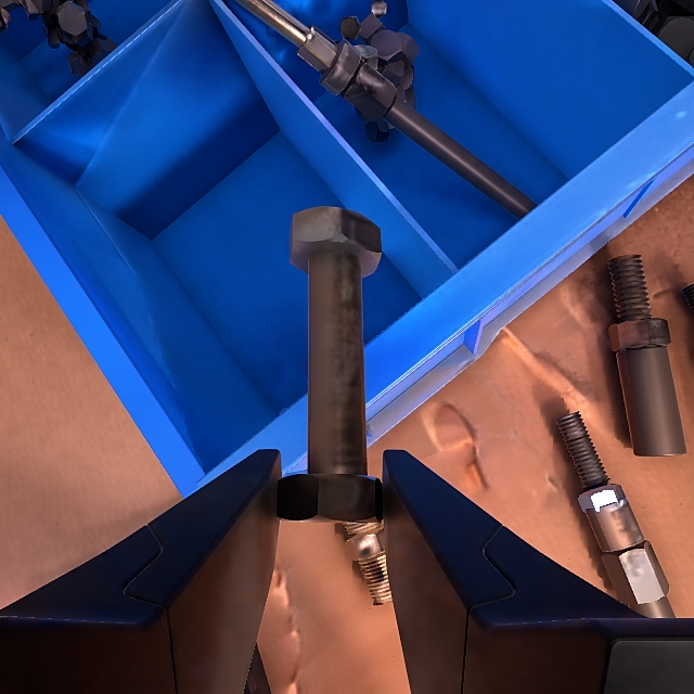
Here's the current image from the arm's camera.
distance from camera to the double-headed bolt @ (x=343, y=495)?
It's roughly 3.7 inches from the lens.

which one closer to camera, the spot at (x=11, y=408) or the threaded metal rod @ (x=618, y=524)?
Closer: the threaded metal rod @ (x=618, y=524)

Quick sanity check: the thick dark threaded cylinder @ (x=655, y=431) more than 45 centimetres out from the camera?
No

